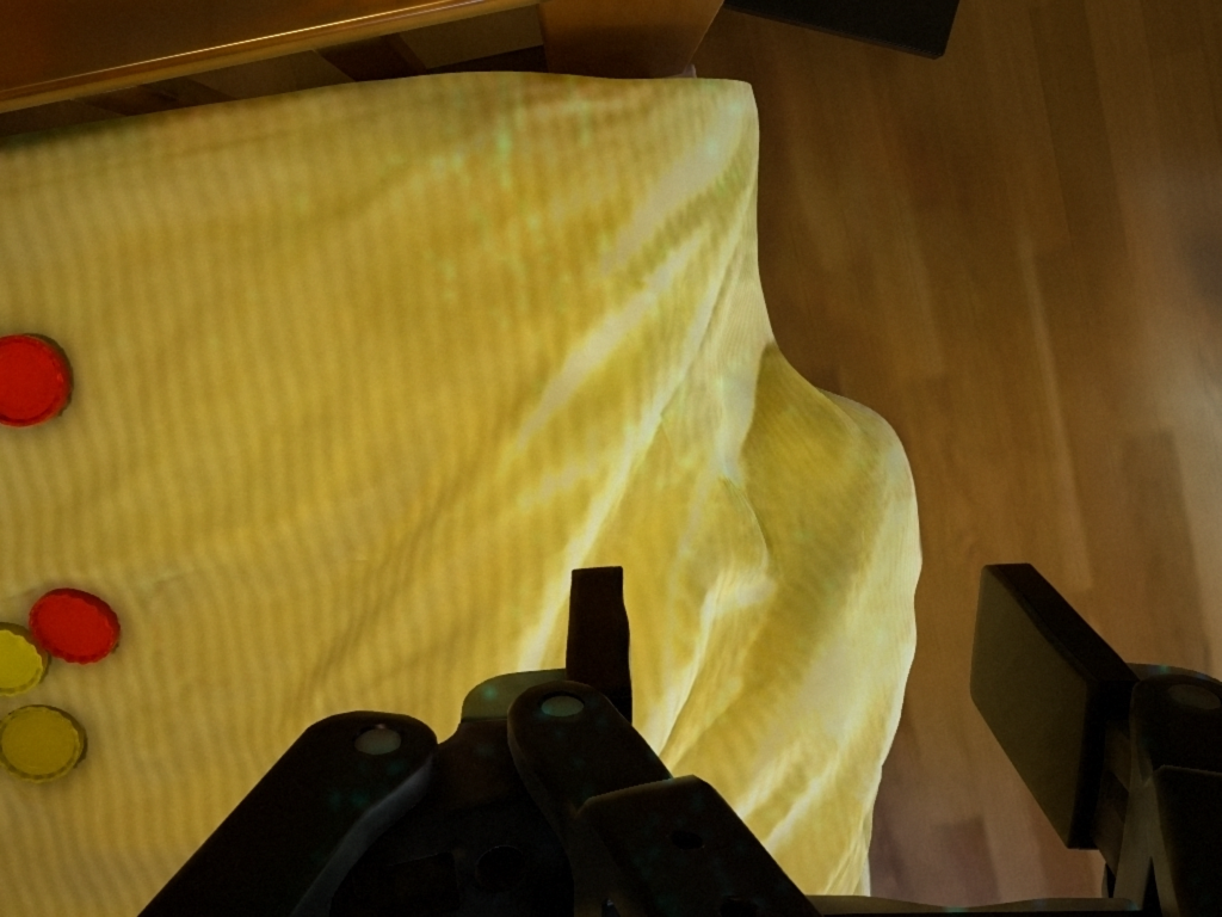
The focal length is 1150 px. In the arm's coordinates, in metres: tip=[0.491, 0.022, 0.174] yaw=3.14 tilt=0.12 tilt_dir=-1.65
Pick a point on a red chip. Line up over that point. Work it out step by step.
Red chip: pixel (78, 634)
Going straight down, the gripper lands at: (664, 397)
Gap right in the image ≈ -0.220 m
Gap up in the image ≈ -0.085 m
Image right, in the arm's axes = (cos(yaw), sin(yaw)) = (cos(3.14), sin(3.14)) = (-1.000, 0.002)
Image up, in the arm's axes = (-sin(yaw), cos(yaw)) = (-0.002, -1.000)
Move = gap right * image right + gap up * image up = -0.220 * (-1.000, 0.002) + (-0.085) * (-0.002, -1.000) = (0.220, 0.085) m
New position = tip + move = (0.491, 0.022) + (0.220, 0.085) = (0.711, 0.107) m
Distance to move = sqrt(0.220^2 + 0.085^2) = 0.236 m
Already lined up (within 0.02 m)? 0.236 >= 0.02, so no
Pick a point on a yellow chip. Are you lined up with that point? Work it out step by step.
Yellow chip: pixel (24, 751)
Going straight down, the gripper lands at: (664, 397)
Gap right in the image ≈ -0.249 m
Gap up in the image ≈ -0.135 m
Image right, in the arm's axes = (cos(yaw), sin(yaw)) = (cos(3.14), sin(3.14)) = (-1.000, 0.002)
Image up, in the arm's axes = (-sin(yaw), cos(yaw)) = (-0.002, -1.000)
Move = gap right * image right + gap up * image up = -0.249 * (-1.000, 0.002) + (-0.135) * (-0.002, -1.000) = (0.249, 0.135) m
New position = tip + move = (0.491, 0.022) + (0.249, 0.135) = (0.740, 0.157) m
Distance to move = sqrt(0.249^2 + 0.135^2) = 0.283 m
Lined up (within 0.02 m)? 0.283 >= 0.02, so no
